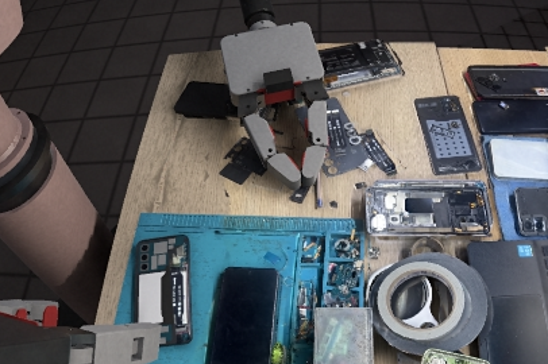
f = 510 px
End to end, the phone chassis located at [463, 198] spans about 16.6 centimeters.
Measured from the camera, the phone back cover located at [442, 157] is 74.1 centimeters away.
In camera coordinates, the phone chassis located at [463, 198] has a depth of 67.1 centimeters.
